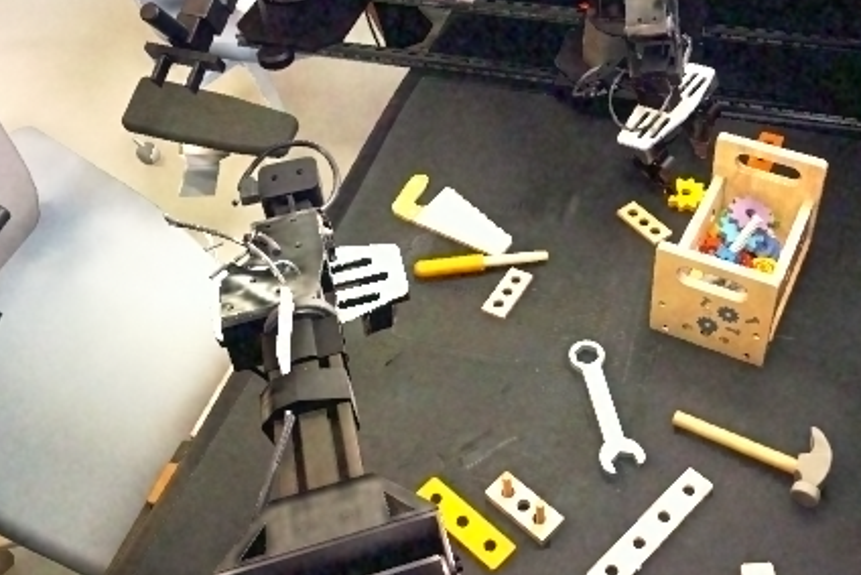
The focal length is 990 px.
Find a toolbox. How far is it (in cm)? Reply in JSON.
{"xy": [683, 301], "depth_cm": 104.9}
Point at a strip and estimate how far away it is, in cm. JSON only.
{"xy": [474, 543], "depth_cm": 91.5}
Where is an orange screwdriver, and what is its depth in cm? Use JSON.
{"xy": [474, 261], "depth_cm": 116.1}
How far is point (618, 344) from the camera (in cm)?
108.6
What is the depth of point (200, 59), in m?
1.240
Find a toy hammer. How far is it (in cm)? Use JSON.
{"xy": [809, 488], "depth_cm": 92.0}
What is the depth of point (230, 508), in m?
0.956
